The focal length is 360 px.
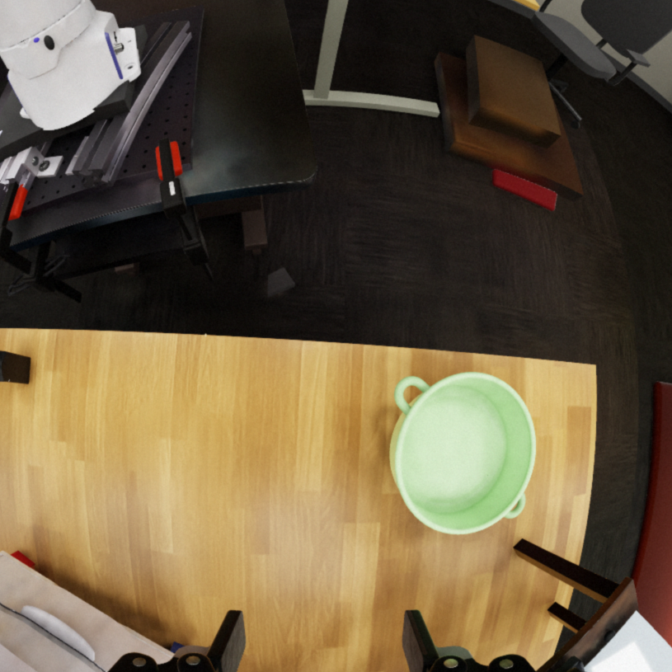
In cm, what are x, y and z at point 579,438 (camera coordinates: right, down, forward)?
(34.6, 13.6, 41.2)

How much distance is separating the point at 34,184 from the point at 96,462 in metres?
0.391

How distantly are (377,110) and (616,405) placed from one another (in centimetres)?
169.1

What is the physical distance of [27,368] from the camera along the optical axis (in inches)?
12.40

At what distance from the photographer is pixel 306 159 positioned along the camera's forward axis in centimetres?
42.3

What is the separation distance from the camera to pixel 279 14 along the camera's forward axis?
488 mm

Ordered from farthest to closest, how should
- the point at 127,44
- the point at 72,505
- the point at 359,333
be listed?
1. the point at 359,333
2. the point at 127,44
3. the point at 72,505

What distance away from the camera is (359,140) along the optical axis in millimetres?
1299

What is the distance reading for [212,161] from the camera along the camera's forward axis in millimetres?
404

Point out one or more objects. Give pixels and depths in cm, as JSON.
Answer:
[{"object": "light green bowl", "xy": [474, 478], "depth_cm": 35.0}, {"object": "black bottle", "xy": [1, 367], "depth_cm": 26.6}]

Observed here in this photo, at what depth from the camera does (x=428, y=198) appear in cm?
129.1

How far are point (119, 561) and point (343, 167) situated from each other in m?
1.338

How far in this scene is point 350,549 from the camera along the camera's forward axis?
343 millimetres

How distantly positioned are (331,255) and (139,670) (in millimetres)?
1179

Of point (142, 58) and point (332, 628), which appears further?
point (142, 58)

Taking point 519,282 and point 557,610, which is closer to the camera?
point 557,610

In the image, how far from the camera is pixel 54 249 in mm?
1036

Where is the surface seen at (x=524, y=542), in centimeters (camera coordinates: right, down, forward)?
(24.5, 25.8, 36.2)
